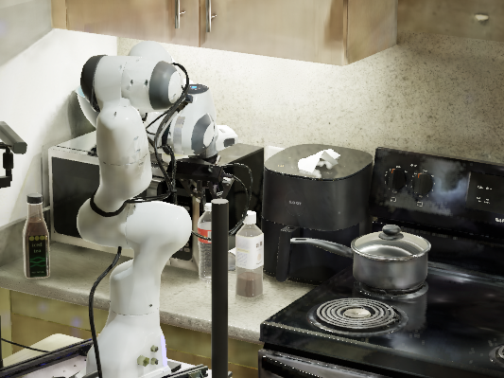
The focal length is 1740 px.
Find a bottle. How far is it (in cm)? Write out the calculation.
Position in the image: (252, 247)
Opposite edges: (249, 223), (249, 298)
Span in pixels = 298 - 223 = 75 px
True span ≈ 18.8 cm
Depth = focal length * true span / span in pixels = 1740 * 18.8 / 75 = 436.2 cm
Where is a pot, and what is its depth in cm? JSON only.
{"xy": [401, 276], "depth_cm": 418.3}
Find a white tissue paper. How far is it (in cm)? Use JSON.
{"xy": [328, 153], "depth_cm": 437.6}
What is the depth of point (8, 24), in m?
4.415
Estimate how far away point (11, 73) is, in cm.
445.7
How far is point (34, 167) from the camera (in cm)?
460.6
